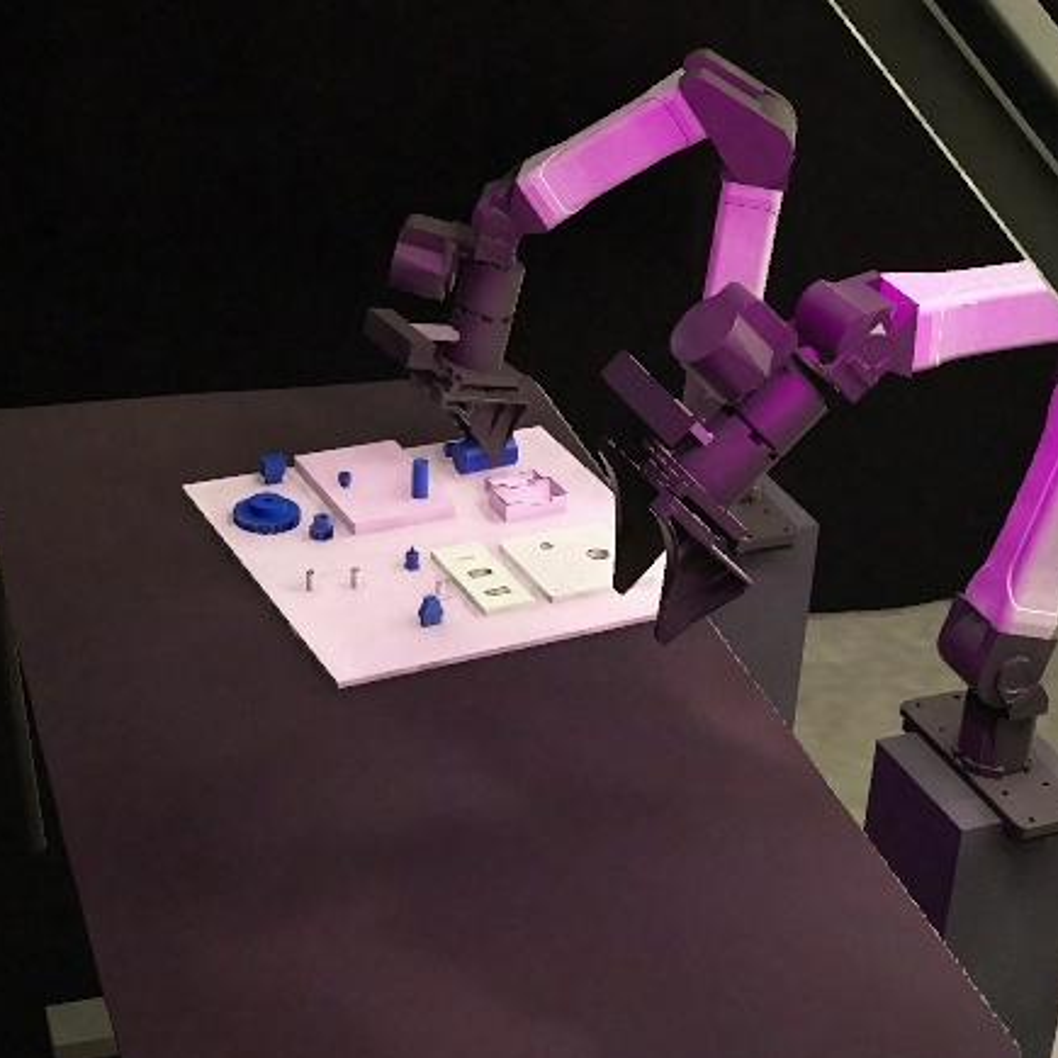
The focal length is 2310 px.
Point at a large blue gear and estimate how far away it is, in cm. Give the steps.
Pixel: (261, 516)
Opposite edges: (233, 513), (300, 513)
Apparent span = 300 - 233 = 67 px
True span ≈ 6.2 cm
Depth = focal length · true span / apparent span = 2310 · 6.2 / 67 = 213.8 cm
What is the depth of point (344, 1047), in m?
1.562
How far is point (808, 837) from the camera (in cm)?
182.7
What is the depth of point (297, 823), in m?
1.777
